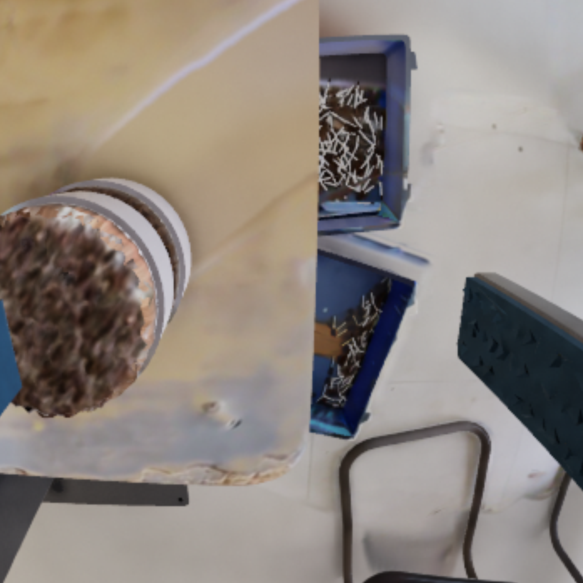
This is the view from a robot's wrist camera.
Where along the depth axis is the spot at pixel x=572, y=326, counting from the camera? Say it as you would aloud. Seven centimetres
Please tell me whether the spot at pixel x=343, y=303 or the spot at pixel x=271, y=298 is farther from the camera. The spot at pixel x=343, y=303
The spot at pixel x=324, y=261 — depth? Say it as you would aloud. One hundred twenty centimetres
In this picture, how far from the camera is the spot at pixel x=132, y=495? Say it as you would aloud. One hundred centimetres
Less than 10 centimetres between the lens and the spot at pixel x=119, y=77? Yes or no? No
